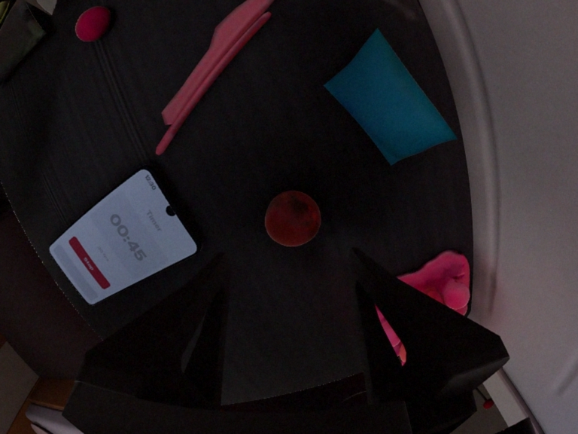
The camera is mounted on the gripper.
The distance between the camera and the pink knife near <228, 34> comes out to 0.126 m.
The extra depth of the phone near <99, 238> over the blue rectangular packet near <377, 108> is 0.045 m.
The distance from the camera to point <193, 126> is 0.149 m.
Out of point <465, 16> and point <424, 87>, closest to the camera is point <465, 16>.
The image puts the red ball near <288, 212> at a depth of 0.144 m.
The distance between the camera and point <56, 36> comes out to 0.112 m.
